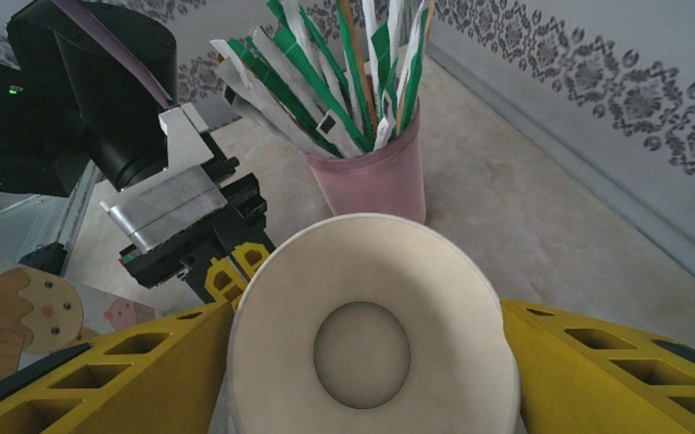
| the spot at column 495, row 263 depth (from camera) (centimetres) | 28.0 |
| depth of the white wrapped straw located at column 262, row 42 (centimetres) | 17.1 |
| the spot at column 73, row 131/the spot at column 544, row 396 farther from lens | spot at column 73, row 131 |
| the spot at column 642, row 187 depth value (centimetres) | 28.7 |
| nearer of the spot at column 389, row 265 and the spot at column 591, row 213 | spot at column 389, row 265 |
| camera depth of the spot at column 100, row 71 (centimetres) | 14.6 |
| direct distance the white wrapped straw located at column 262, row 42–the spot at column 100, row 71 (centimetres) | 8.7 |
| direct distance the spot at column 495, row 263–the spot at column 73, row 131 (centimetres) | 37.0 |
